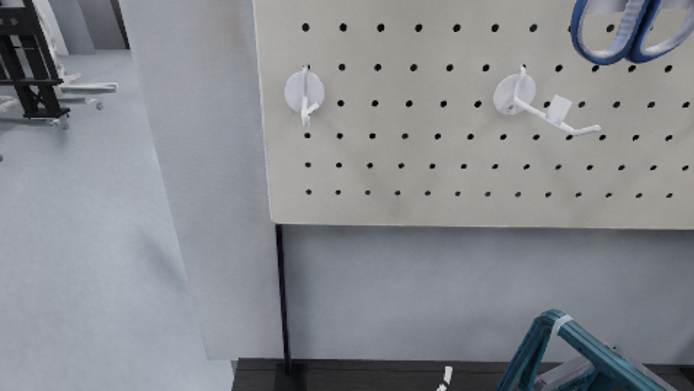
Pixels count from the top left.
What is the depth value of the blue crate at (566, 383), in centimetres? ~38.9 centimetres.
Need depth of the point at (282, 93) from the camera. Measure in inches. ~12.7 inches.
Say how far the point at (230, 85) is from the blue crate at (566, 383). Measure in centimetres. ~44.0 centimetres.
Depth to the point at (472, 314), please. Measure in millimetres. ~510 millimetres.
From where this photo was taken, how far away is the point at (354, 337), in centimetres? ~52.4 centimetres.
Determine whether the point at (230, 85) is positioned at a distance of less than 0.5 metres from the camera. Yes.
